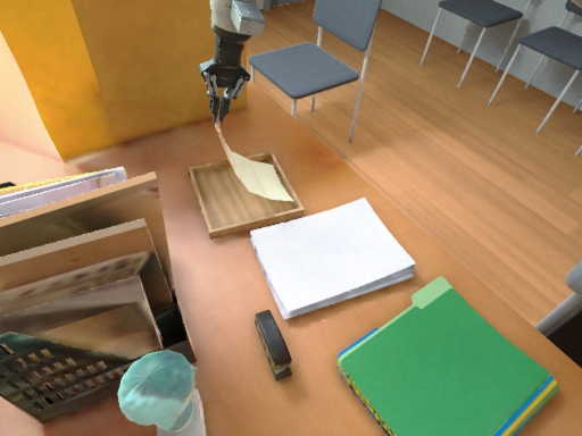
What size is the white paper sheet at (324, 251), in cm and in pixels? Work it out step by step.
True size ~ 29.8 cm
Endpoints: (267, 272), (387, 229)
Size in the image = sqrt((387 - 267)**2 + (272 - 229)**2) = 127 px
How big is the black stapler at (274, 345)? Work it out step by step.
True size ~ 12.5 cm
Endpoints: (262, 311), (286, 378)
Size in the image = sqrt((286 - 262)**2 + (378 - 311)**2) = 71 px
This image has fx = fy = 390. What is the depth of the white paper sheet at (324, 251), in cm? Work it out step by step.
Distance = focal length * true size / size in the image = 390 * 29.8 / 127 = 91.5 cm
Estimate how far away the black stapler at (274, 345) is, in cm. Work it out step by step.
Distance = focal length * true size / size in the image = 390 * 12.5 / 71 = 68.7 cm
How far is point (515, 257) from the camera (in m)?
1.897
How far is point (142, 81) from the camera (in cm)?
101.1
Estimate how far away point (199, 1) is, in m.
0.956
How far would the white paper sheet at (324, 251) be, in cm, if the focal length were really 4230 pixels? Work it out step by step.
Distance = focal length * true size / size in the image = 4230 * 29.8 / 127 = 992.6 cm
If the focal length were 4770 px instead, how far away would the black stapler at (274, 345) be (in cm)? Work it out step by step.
Distance = focal length * true size / size in the image = 4770 * 12.5 / 71 = 839.8 cm
